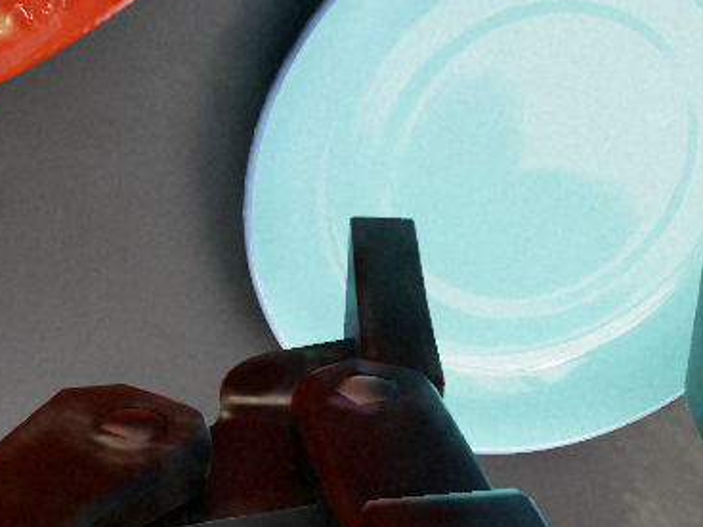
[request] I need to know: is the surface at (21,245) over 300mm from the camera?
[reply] no
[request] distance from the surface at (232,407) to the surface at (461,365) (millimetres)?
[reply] 137mm or so.
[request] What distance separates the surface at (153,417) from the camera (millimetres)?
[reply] I'd estimate 120mm.
